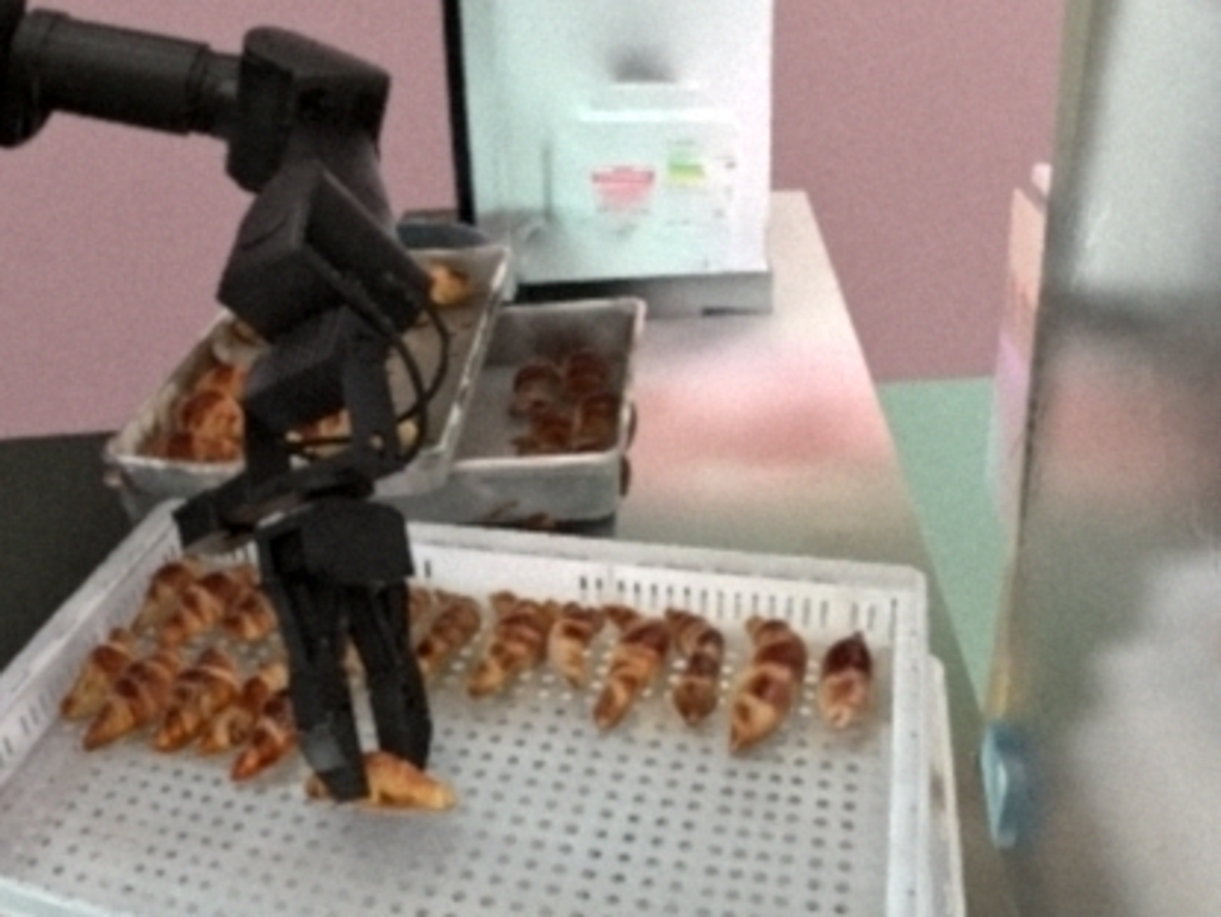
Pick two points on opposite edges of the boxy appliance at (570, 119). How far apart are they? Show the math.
True size ≈ 44.1 cm
Edges: (449, 119), (769, 119)
Apparent size = 769 - 449 = 320 px
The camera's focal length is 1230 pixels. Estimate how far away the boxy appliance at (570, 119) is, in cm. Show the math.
Depth = focal length × true size / apparent size = 1230 × 44.1 / 320 = 169.5 cm
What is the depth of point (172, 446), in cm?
93.8
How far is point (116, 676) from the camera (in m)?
0.765
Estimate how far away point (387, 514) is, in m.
0.712
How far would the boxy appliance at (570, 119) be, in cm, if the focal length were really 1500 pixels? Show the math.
Depth = focal length × true size / apparent size = 1500 × 44.1 / 320 = 206.7 cm
